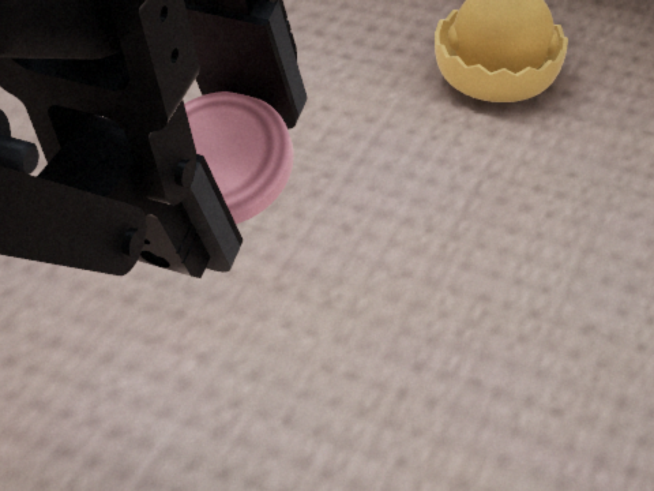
Depth-wise, which is further back, the yellow container at pixel x=484, y=87 or the point at x=207, y=221?
1. the yellow container at pixel x=484, y=87 2. the point at x=207, y=221
=> 1.
Can you measure the yellow container at pixel x=484, y=87 to the point at x=196, y=247?
1. 22.7 cm 2. 34.1 cm
=> 1.
At what distance from the camera does the point at x=220, y=89 appear?
1. 55.7 cm 2. 15.4 cm 3. 29.3 cm
=> 3.
how far is it the point at x=18, y=75 to the point at x=79, y=199
1. 14.3 cm 2. 30.9 cm 3. 3.1 cm 4. 6.6 cm
=> 3.
Need the farther of the point at x=196, y=247 and the point at x=79, y=199 from the camera.
1. the point at x=79, y=199 2. the point at x=196, y=247
=> 2.
